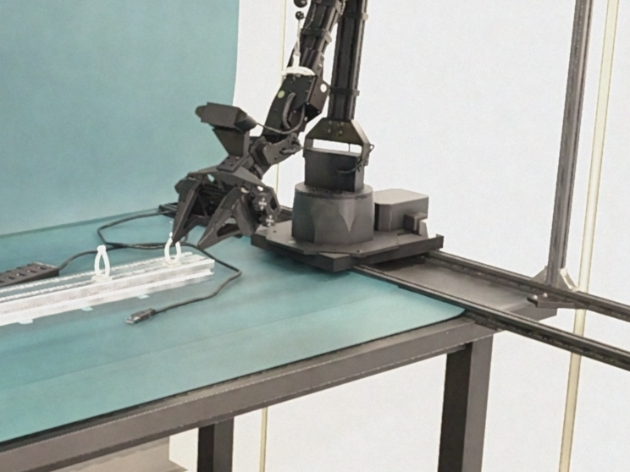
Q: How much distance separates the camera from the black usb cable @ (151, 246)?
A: 6.5 ft
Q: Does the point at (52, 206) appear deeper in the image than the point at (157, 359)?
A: yes
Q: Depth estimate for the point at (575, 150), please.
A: 5.9 ft
